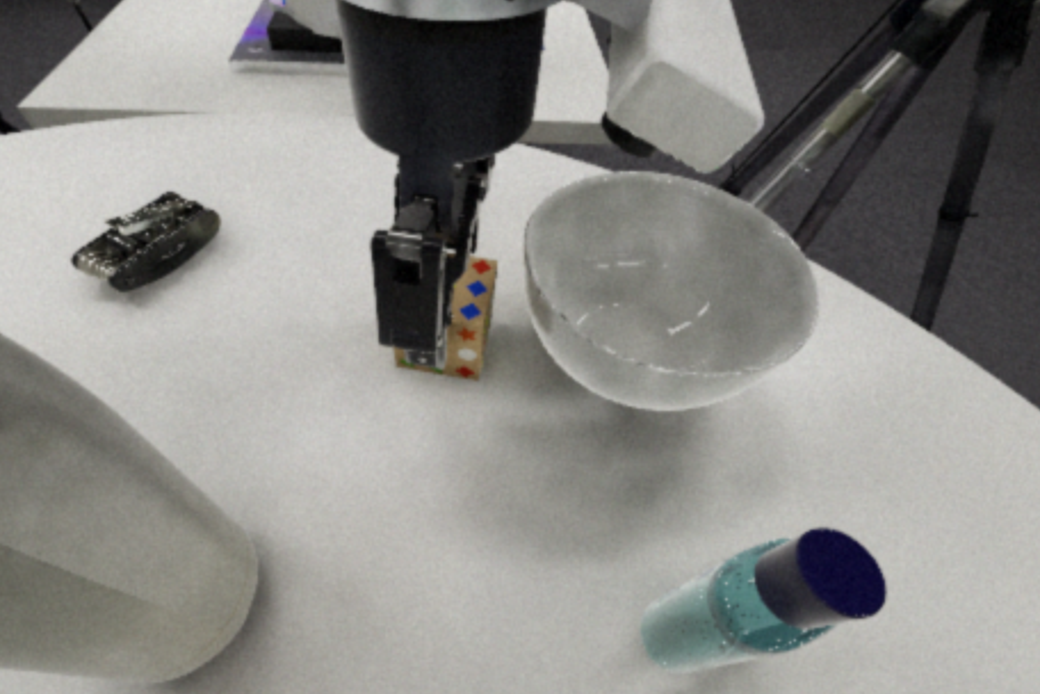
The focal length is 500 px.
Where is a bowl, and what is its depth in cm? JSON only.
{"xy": [623, 256], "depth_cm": 34.7}
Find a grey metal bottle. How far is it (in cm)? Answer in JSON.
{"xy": [19, 478], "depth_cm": 10.5}
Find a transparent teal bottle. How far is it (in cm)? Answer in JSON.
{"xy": [685, 633], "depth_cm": 19.0}
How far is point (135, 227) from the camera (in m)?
0.33
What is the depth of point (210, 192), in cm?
41.3
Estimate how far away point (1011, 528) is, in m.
0.27
